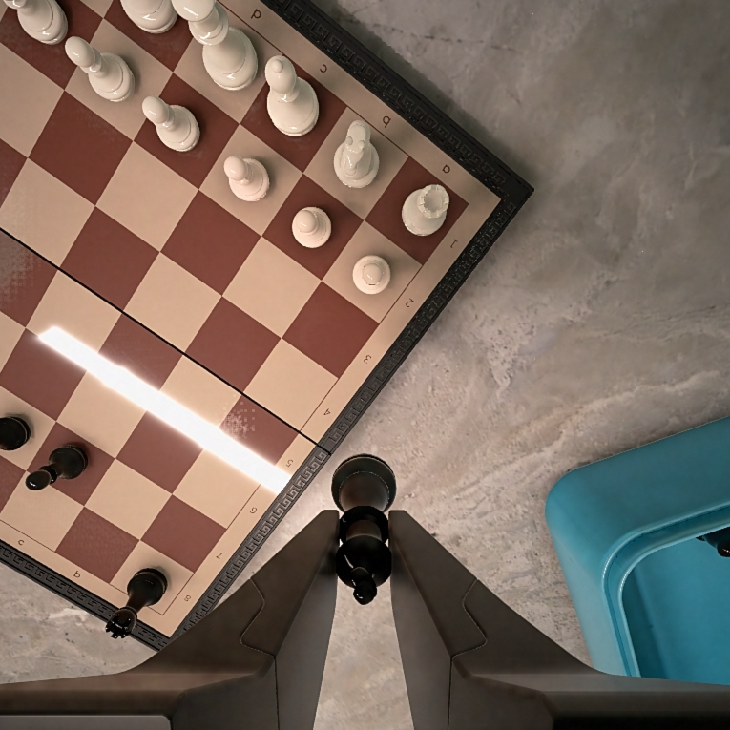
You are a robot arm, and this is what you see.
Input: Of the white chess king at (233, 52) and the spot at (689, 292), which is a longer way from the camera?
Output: The spot at (689, 292).
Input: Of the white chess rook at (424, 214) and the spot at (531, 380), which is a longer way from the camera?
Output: The spot at (531, 380).
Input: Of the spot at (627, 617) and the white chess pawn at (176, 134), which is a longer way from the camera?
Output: The spot at (627, 617).
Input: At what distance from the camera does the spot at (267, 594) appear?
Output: 6.3cm.
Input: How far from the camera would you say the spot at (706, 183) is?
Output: 18.3cm.
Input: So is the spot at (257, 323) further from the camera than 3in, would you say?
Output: Yes.
